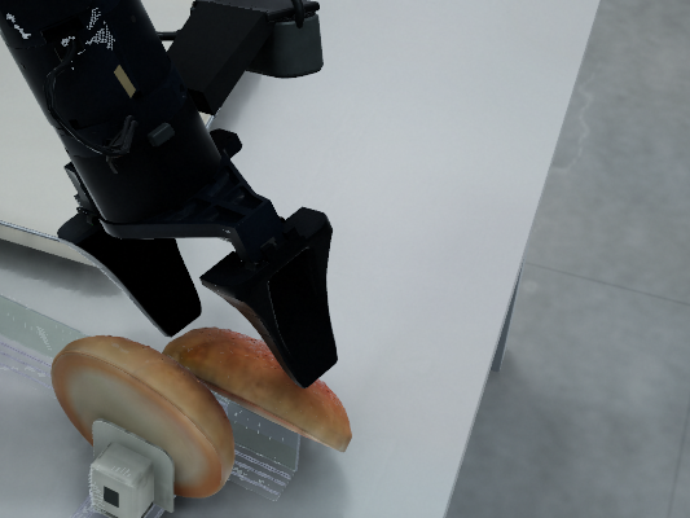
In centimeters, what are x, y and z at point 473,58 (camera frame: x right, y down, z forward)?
(7.6, -11.9, 105.3)

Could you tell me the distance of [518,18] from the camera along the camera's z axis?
42.61 inches

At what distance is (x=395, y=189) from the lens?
0.973 meters

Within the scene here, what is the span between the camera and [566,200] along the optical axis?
2051 mm

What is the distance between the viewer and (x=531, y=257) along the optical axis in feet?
6.511

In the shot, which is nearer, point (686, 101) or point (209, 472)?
point (209, 472)

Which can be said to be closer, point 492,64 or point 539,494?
point 492,64

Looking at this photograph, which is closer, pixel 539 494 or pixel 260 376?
pixel 260 376

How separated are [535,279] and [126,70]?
50.96 inches

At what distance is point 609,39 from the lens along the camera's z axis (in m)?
2.256

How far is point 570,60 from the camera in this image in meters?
1.059

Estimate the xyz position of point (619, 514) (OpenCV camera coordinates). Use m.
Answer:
(0.272, 0.254, 1.753)

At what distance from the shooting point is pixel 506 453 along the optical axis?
1794mm

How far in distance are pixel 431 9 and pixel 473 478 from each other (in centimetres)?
78.6

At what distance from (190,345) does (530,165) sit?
0.284 m

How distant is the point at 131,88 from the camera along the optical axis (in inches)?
27.92

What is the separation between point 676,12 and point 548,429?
2.391 feet
